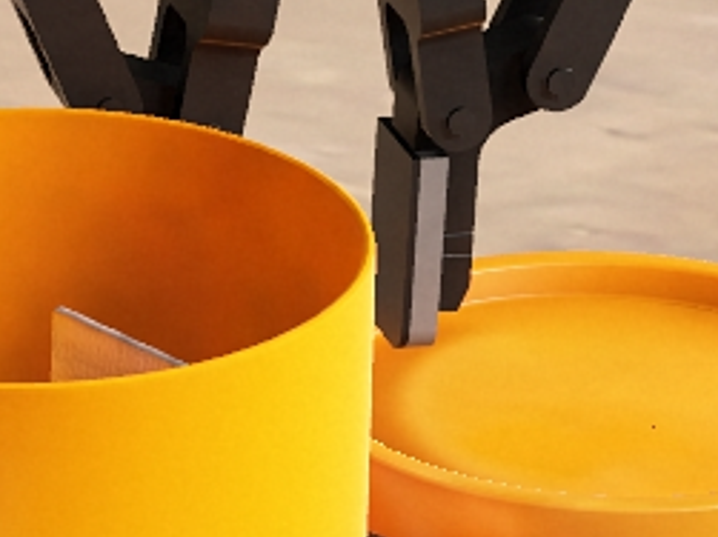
depth reading for the point at 67,67: 99.4 centimeters
farthest of the point at 250,504 and the point at 467,469: The point at 467,469
the point at 153,327 distance to camera: 97.5 centimeters
depth at the point at 516,318: 110.0 centimeters
